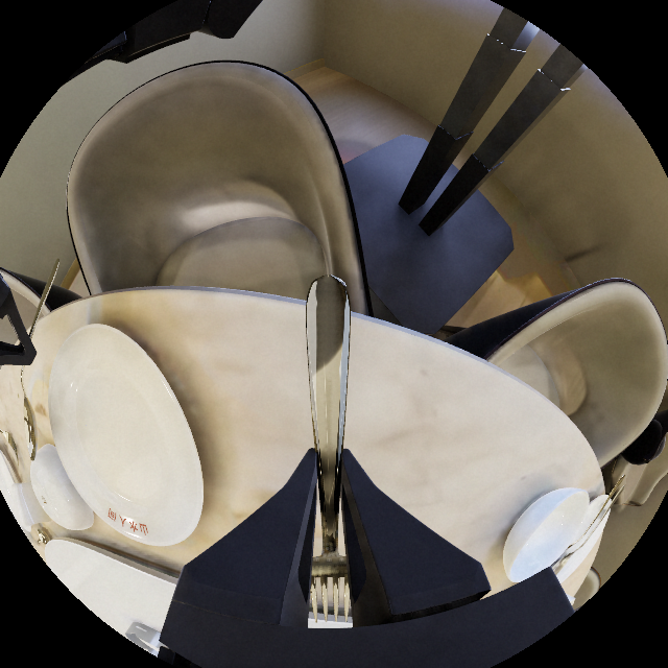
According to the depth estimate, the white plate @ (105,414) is 5.9 inches from the camera.
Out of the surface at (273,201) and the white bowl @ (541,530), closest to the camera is the white bowl @ (541,530).
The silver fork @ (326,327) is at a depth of 4.0 inches.
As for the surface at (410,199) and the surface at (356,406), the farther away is the surface at (410,199).
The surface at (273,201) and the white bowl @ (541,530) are 26.8 inches apart.
